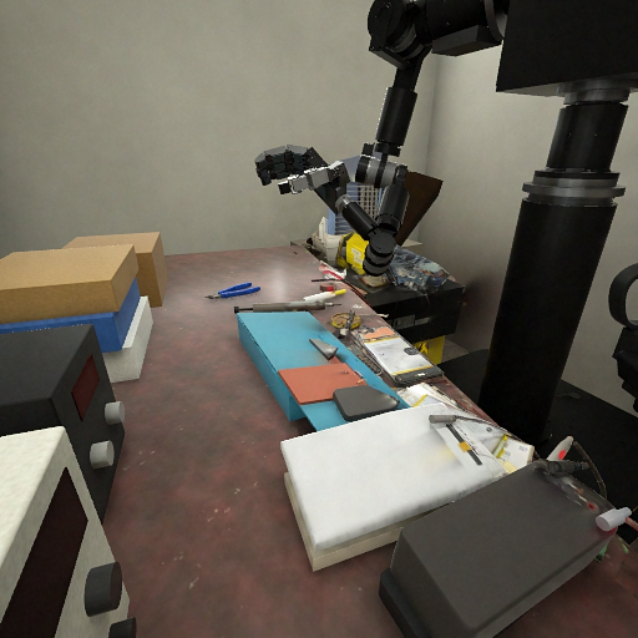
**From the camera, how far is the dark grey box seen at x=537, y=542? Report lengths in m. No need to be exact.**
0.23 metres.

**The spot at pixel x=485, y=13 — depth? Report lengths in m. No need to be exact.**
0.71 metres.

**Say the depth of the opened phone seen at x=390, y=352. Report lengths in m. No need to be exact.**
0.55 metres.

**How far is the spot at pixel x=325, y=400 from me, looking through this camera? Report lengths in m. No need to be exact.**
0.40 metres.

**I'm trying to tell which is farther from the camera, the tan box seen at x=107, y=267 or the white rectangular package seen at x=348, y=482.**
The tan box.

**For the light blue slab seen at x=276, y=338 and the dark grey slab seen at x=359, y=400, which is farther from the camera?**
The light blue slab.

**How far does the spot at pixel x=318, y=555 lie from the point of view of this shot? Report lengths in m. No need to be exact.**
0.27 metres.

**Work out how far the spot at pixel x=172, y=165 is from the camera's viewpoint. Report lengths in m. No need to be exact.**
1.47 metres.

